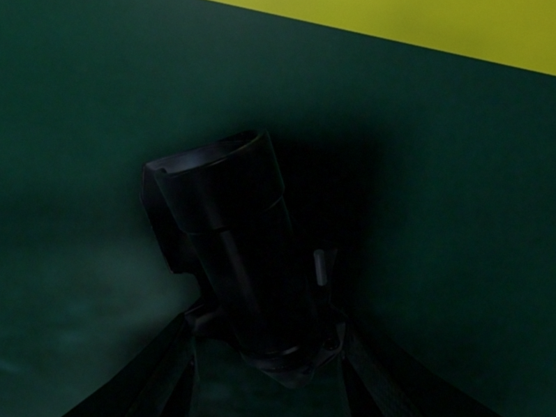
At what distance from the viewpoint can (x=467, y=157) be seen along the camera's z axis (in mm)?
79

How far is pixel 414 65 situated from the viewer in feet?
0.228

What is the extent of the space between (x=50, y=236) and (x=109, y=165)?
0.088 ft

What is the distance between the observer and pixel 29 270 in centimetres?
8.5

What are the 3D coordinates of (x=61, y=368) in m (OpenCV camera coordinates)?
(-0.072, 0.053, 0.102)

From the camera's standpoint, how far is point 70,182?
75 millimetres

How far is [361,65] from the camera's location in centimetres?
6.9

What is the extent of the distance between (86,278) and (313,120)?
0.242 feet

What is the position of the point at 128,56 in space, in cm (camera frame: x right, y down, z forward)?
(-3.0, -3.1, 6.5)

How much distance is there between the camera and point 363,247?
0.088 m

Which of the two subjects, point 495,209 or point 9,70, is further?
point 495,209

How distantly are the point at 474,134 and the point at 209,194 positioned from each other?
6.1 cm

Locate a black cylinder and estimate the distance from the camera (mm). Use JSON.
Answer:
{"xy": [266, 264], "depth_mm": 69}

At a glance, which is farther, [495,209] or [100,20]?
[495,209]

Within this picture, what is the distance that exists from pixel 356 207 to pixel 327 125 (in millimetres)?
22

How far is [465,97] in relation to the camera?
0.073 metres

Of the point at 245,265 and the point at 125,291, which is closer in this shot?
the point at 245,265

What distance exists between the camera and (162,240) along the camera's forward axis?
0.249 feet
